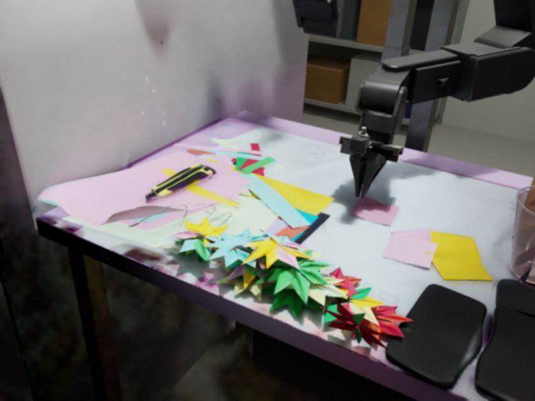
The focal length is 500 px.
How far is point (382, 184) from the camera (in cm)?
99.4
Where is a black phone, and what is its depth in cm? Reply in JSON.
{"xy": [430, 336], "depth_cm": 61.8}
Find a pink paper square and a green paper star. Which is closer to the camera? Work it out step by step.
Pink paper square: at (379, 209), depth ≈ 90.0 cm
Green paper star: at (285, 278), depth ≈ 65.3 cm
Compare the depths: 65.3 < 90.0
Closer: green paper star
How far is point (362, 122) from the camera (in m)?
0.853
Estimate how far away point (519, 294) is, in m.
0.703
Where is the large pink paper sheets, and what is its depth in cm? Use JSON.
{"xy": [109, 203], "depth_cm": 85.6}
